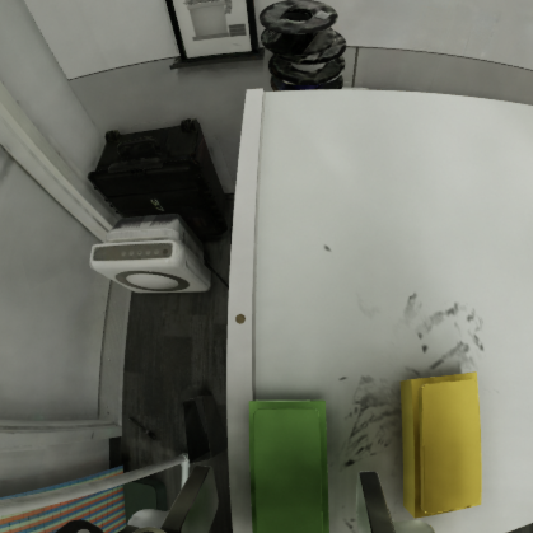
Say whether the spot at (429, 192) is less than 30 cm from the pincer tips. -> Yes
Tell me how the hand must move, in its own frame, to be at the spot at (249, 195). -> 2.6 cm left; 12.0 cm up; 8.3 cm forward
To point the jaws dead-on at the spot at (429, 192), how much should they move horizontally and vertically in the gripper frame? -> 8.0 cm right; 12.3 cm up
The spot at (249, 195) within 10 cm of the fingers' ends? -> No
